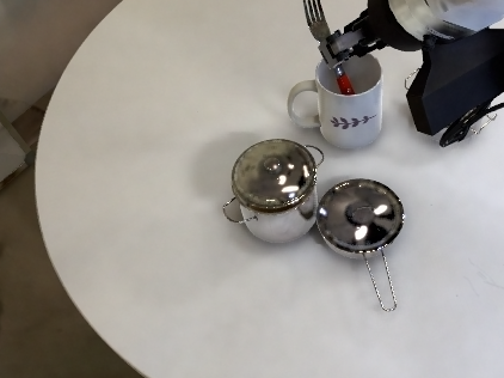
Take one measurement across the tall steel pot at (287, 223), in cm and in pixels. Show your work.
Real size: about 10.4 cm
Edges: (224, 216), (316, 208)
Size in the image = sqrt((316 - 224)^2 + (216 - 208)^2) = 92 px
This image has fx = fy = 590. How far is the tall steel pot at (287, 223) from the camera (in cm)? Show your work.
Distance = focal length * real size / size in the image = 590 * 10.4 / 92 = 66.7 cm
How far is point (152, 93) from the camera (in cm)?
83.7
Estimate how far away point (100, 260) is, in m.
0.68
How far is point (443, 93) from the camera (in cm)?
46.8
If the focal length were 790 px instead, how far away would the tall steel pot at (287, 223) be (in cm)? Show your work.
Distance = focal length * real size / size in the image = 790 * 10.4 / 92 = 89.3 cm
